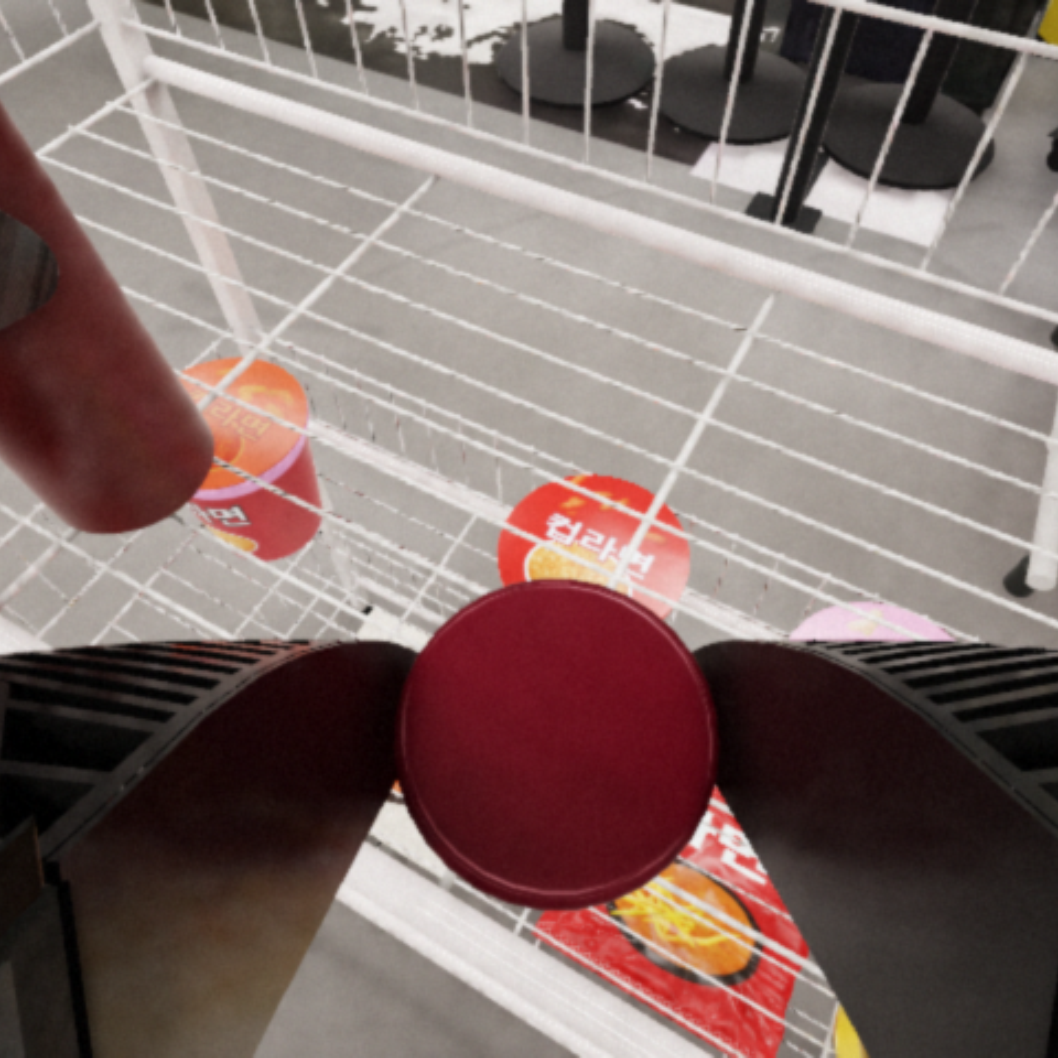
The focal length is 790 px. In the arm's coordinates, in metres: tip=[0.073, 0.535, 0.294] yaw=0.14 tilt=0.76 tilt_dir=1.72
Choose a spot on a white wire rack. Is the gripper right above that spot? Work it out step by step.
White wire rack: pixel (139, 84)
Going straight down, the gripper lands at: (548, 938)
Error right in the picture ≈ -0.203 m
Error up in the picture ≈ 0.354 m
Picture right, in the arm's axes = (cos(yaw), sin(yaw)) = (cos(0.14), sin(0.14)) = (0.990, 0.140)
Picture up, in the arm's axes = (-sin(yaw), cos(yaw)) = (-0.140, 0.990)
Move = error right · picture right + error up · picture up = -0.203 · (0.990, 0.140) + 0.354 · (-0.140, 0.990) = (-0.251, 0.322) m
New position = tip + move = (0.073, 0.535) + (-0.251, 0.322) = (-0.178, 0.857) m
Distance to move = √((-0.251)² + 0.322²) = 0.408 m
Lined up (within 0.02 m)? 0.408 ≥ 0.02, so no
